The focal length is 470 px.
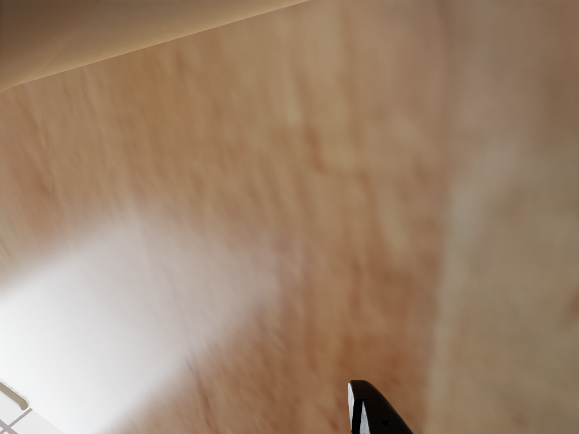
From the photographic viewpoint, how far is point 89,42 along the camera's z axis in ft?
0.103

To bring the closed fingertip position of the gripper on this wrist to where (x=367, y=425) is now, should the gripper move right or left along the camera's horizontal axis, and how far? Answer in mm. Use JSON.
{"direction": "right", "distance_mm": 18}

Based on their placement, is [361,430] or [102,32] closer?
[102,32]

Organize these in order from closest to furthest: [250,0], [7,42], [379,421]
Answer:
[7,42] < [250,0] < [379,421]

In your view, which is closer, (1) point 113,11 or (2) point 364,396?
(1) point 113,11

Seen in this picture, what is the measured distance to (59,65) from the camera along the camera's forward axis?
3.4 cm

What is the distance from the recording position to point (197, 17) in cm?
4.0

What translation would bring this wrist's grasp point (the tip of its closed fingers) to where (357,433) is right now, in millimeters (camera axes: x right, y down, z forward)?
(17, 10, -7)

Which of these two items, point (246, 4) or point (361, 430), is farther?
point (361, 430)

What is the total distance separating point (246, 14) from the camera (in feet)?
0.167

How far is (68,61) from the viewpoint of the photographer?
0.034 metres

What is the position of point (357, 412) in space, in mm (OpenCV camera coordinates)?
(16, 44, 107)

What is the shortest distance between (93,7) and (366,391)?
0.100 m

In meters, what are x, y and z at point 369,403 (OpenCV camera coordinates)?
(0.018, 0.041, 0.103)

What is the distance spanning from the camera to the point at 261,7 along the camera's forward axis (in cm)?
5.0

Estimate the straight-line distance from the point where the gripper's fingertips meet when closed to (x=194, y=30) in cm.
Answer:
9.3

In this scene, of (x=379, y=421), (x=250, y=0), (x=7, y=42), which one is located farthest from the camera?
(x=379, y=421)

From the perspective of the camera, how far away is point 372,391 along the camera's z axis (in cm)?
10.7

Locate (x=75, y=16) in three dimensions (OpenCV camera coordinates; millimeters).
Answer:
(-12, -11, 26)

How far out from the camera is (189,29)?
43 mm

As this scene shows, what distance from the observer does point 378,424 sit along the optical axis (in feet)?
0.320
